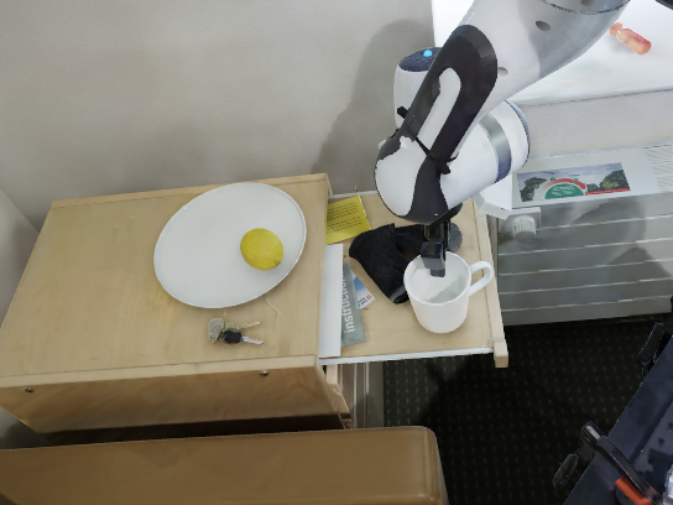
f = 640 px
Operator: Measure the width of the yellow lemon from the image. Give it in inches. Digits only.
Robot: 2.7
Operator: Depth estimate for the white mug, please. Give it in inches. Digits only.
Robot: 36.5
